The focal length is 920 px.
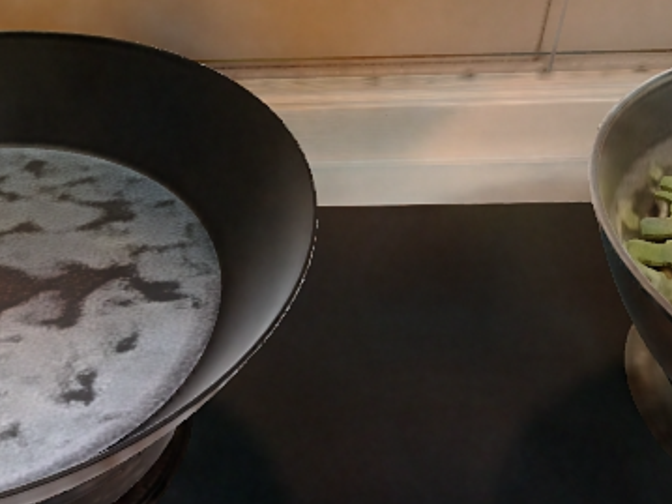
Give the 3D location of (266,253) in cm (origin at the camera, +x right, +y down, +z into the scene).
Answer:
(-3.2, 0.1, 42.5)

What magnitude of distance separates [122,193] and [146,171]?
0.079 feet

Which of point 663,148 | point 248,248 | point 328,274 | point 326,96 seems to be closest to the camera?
point 248,248

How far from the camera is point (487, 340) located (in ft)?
1.805

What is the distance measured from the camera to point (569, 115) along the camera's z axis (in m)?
0.696

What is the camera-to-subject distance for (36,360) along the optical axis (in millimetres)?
391

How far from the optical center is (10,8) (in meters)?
0.609

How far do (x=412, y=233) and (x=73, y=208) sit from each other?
0.237 metres

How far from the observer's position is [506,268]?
1.964ft

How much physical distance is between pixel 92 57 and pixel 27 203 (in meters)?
0.098

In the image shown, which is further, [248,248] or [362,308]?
[362,308]

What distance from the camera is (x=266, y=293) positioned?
0.399m

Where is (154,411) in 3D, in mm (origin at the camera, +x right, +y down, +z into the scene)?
(-75, 66, 374)

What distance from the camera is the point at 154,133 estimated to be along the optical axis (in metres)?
0.509

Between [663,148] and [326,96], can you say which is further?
[326,96]

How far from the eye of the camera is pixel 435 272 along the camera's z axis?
592mm

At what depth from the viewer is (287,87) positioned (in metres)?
0.673

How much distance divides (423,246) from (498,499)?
19.2 cm

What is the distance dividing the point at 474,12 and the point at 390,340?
250 millimetres

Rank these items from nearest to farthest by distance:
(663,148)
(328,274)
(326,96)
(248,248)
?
(248,248), (663,148), (328,274), (326,96)

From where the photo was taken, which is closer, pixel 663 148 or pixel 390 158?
pixel 663 148

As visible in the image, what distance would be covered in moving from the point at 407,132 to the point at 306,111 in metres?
0.078

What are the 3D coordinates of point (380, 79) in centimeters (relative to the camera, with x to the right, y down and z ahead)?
(3.1, -12.5, 67.9)
